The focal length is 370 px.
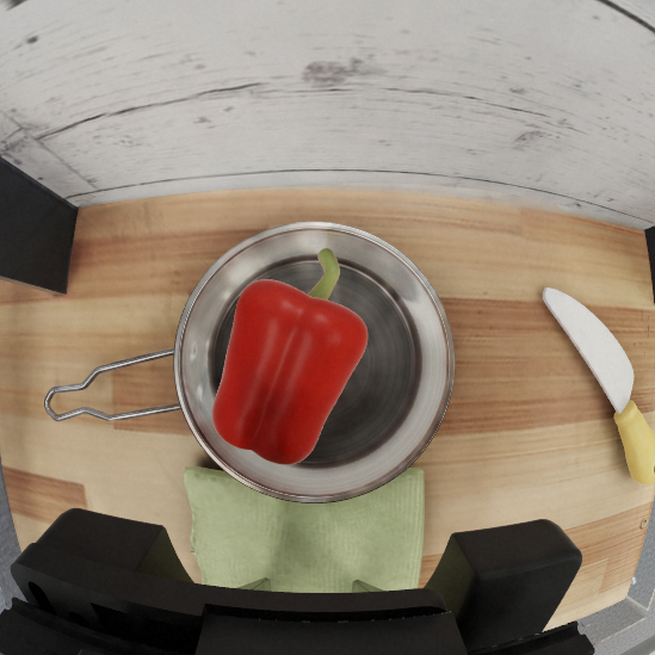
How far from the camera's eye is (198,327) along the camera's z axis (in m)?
0.13

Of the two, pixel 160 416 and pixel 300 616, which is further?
pixel 160 416

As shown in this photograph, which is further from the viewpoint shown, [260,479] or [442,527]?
[442,527]

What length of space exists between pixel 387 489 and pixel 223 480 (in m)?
0.07

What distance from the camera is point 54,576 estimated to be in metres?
0.03

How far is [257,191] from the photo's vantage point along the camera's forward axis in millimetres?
155

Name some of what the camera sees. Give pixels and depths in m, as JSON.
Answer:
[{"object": "knife", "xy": [604, 358], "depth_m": 0.146}, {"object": "red bell pepper", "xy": [292, 354], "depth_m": 0.103}]

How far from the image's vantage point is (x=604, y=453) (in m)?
0.15

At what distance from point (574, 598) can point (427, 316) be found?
20.0cm

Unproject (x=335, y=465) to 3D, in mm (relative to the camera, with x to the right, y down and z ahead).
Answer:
(3, 57, 143)

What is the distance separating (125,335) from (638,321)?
0.880ft

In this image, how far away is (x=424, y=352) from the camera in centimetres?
14.4

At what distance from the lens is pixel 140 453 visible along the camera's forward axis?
0.472 ft

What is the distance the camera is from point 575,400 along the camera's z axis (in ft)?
0.49

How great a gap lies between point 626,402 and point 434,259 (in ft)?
0.42

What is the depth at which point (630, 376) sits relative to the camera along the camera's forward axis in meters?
0.14

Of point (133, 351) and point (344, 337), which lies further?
point (133, 351)

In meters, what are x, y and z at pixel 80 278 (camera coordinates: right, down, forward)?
(-0.121, -0.025, 0.150)
